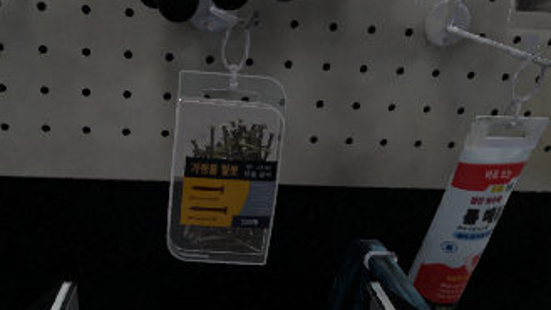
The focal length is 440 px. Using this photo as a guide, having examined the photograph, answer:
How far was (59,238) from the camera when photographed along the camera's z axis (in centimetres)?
39.7

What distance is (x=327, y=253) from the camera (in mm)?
478

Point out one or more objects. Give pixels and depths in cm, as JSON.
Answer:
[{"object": "clear pack", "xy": [213, 230], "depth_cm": 26.1}]

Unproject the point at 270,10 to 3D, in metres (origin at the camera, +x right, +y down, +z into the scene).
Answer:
(-0.005, -0.101, 0.302)

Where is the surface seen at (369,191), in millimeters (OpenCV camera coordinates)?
(88, 35, 458)

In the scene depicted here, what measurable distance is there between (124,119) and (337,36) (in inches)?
6.56

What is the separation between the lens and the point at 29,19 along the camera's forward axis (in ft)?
0.858

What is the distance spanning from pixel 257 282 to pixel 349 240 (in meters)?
0.105

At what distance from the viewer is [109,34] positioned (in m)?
0.279

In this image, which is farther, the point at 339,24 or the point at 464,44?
the point at 464,44

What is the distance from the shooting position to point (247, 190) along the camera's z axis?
25.7 cm

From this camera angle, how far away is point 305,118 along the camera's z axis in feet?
1.122

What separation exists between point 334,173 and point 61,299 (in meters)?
0.263

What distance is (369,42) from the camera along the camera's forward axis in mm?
331

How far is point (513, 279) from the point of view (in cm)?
53.6

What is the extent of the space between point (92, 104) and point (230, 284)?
0.255m

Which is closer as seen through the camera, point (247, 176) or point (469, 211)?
point (247, 176)

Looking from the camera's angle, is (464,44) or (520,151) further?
(464,44)
